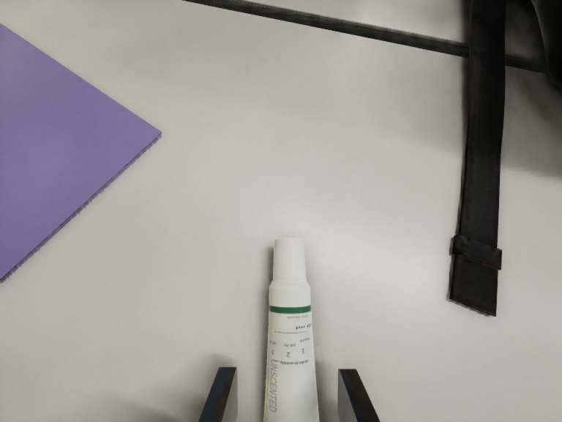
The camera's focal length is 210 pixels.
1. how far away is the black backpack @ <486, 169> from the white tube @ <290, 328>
17.4 centimetres
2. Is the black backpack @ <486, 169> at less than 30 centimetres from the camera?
yes
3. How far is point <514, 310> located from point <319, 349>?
11.7 centimetres
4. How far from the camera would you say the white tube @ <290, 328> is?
9.8 centimetres
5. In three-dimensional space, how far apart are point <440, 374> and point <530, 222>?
11.8 centimetres
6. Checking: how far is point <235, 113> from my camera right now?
17.1 centimetres
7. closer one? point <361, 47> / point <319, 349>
point <319, 349>
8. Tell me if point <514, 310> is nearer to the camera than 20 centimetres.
yes
